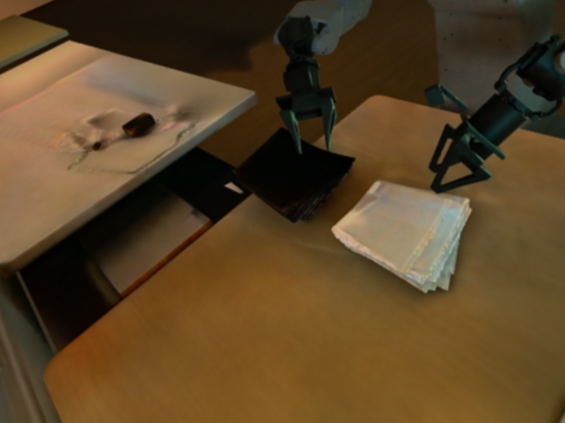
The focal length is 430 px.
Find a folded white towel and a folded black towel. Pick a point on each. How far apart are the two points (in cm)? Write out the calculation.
Folded white towel: pixel (409, 243), depth ~ 61.9 cm
Folded black towel: pixel (304, 177), depth ~ 75.9 cm
Offset in the image plane ~ 17.2 cm
Depth offset = 75.9 - 61.9 = 14.0 cm
Straight-line distance = sqrt(offset in the image plane**2 + depth offset**2) = sqrt(17.2**2 + 14.0**2) = 22.2 cm
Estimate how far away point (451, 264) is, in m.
0.64
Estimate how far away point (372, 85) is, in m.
2.56
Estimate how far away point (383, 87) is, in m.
2.51
